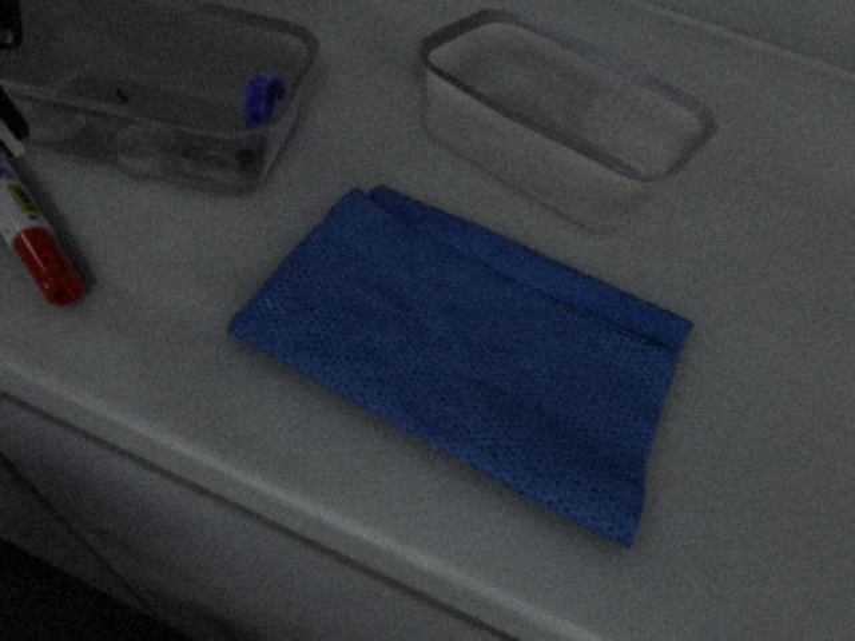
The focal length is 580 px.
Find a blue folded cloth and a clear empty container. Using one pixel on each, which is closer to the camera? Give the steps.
Blue folded cloth: pixel (453, 322), depth: about 28.7 cm
Clear empty container: pixel (505, 90), depth: about 43.0 cm
Compare the depths: 28.7 < 43.0
Answer: blue folded cloth
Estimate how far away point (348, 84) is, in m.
0.410
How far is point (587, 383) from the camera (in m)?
0.276
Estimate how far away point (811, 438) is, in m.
0.287
